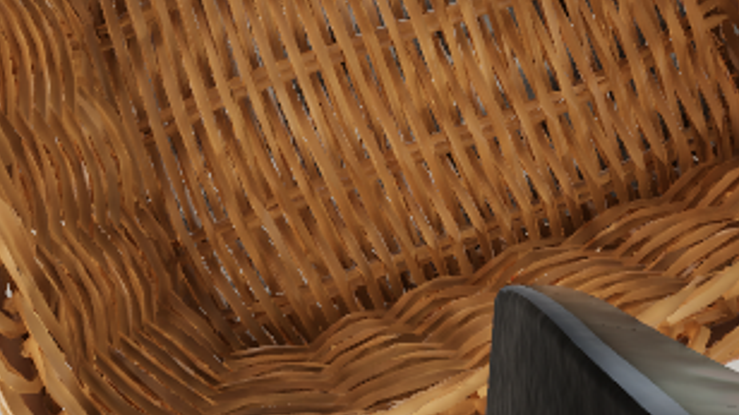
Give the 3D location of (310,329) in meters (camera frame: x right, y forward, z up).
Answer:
(-0.013, 0.231, -0.026)

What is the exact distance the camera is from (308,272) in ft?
0.750

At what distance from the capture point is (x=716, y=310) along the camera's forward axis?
188mm

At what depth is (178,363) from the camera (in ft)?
0.669

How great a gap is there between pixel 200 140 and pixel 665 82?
0.101 m

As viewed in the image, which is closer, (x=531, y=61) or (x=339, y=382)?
(x=339, y=382)

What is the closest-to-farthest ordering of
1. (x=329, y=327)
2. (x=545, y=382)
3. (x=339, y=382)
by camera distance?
(x=545, y=382) < (x=339, y=382) < (x=329, y=327)

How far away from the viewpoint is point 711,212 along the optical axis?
225mm

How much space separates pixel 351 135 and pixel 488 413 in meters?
0.135

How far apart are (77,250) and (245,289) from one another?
4.4 centimetres

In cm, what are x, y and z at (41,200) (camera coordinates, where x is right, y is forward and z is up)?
(-6.0, 19.2, 0.1)

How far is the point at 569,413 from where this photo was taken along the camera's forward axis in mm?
80

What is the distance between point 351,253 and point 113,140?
0.183 ft

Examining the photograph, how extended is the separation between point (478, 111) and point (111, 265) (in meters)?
0.087

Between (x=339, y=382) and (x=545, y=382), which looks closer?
(x=545, y=382)

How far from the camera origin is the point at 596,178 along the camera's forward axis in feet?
0.772

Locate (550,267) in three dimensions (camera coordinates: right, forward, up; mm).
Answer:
(37, 221, -12)

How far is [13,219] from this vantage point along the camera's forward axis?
177 millimetres

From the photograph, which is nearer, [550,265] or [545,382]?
[545,382]

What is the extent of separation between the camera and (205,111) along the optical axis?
22.9cm

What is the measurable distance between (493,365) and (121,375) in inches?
4.18

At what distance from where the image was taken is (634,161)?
0.236 meters

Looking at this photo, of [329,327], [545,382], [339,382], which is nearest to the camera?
[545,382]
